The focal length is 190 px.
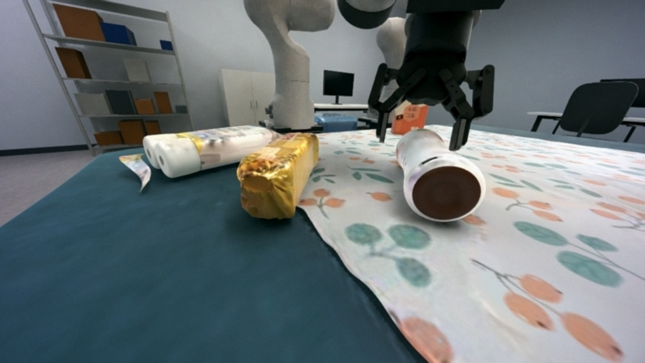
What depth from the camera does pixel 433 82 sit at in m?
0.252

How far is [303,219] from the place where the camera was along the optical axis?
190mm

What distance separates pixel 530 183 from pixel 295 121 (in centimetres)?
54.9

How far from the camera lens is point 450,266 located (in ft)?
0.453

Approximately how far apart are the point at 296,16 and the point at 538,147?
76.1cm

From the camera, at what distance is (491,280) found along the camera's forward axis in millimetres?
129

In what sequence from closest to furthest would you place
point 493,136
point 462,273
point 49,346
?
point 49,346, point 462,273, point 493,136

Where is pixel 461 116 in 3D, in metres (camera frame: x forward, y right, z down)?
(0.247, 0.176, -0.082)

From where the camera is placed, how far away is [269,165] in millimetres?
160

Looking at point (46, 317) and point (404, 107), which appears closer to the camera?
point (46, 317)

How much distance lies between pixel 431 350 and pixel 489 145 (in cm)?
64.4

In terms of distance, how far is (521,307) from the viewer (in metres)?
0.112

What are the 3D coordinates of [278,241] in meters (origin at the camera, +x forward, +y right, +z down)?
(0.161, -0.037, 0.049)

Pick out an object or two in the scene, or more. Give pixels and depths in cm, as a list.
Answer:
- white bottle [426, 157]: 18.4 cm
- golden biscuit pack [279, 176]: 15.2 cm

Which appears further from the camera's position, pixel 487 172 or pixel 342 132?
pixel 342 132

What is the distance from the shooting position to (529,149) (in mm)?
511

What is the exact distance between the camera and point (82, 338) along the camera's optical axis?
0.308ft

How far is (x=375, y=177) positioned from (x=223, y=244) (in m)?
0.215
